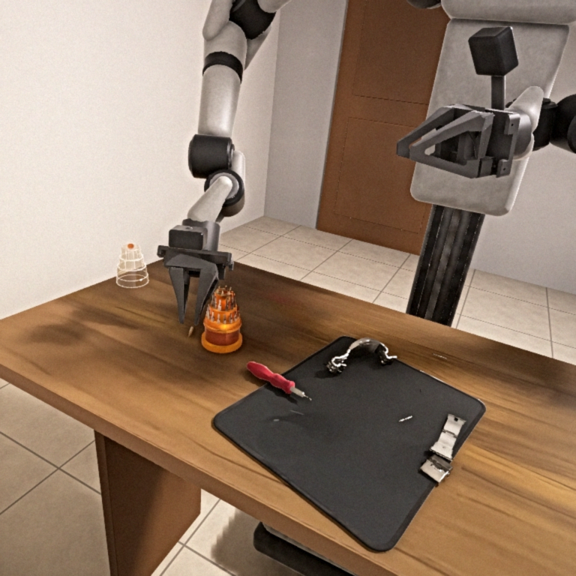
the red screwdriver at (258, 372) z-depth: 54 centimeters
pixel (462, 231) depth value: 89 centimeters
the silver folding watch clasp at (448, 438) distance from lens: 48 centimeters
